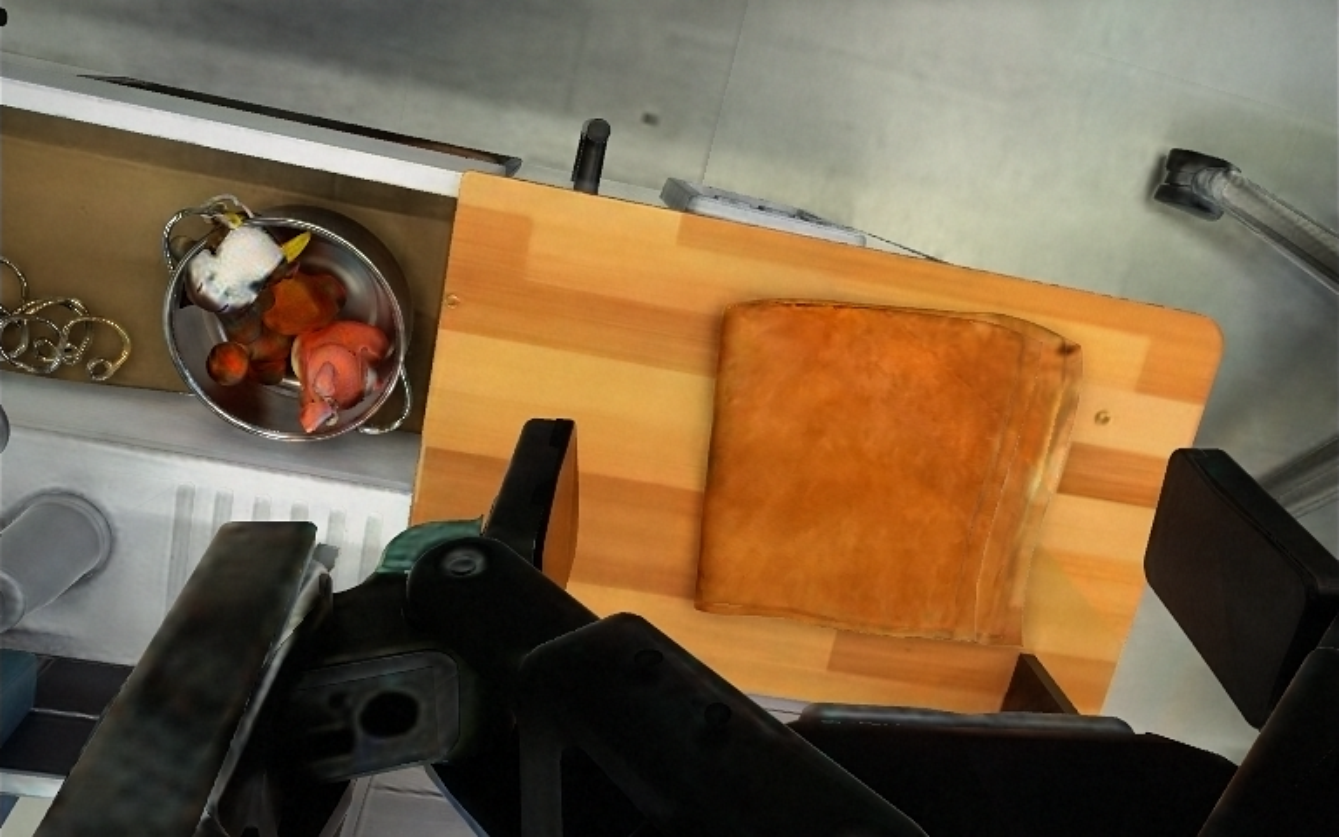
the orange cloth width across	18.7 centimeters
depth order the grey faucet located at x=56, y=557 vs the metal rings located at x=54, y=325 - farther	the metal rings
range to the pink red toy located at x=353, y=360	57.2 centimeters
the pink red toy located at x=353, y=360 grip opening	4.5 centimeters
